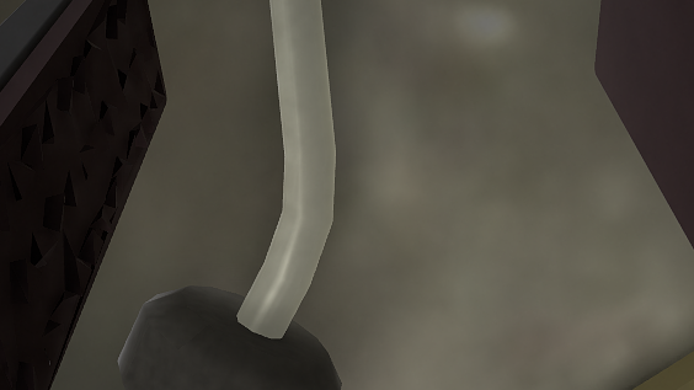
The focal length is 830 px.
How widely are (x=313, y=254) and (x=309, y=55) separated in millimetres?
30

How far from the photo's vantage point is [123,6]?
3.36 inches

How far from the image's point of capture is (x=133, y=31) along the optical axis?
0.296 feet

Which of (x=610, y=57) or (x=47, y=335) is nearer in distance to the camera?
(x=47, y=335)

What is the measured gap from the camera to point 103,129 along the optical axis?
7.6 cm

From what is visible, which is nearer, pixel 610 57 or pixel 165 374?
pixel 610 57

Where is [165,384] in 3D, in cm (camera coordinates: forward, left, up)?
(11.9, 2.6, -2.7)

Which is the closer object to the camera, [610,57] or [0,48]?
[0,48]

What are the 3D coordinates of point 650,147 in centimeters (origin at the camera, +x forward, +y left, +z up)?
(8.1, -3.0, 0.5)

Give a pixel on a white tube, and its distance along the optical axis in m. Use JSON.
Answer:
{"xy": [273, 363], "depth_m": 0.122}

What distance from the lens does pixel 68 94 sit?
0.07 metres

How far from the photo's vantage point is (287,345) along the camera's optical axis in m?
0.13

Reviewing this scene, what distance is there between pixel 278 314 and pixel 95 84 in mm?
61

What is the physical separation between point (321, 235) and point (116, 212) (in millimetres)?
52

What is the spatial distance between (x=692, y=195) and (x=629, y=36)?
0.073 feet

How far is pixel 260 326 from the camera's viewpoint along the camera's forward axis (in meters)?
0.13

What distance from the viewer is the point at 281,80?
0.13 metres

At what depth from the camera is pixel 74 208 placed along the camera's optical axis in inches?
2.76
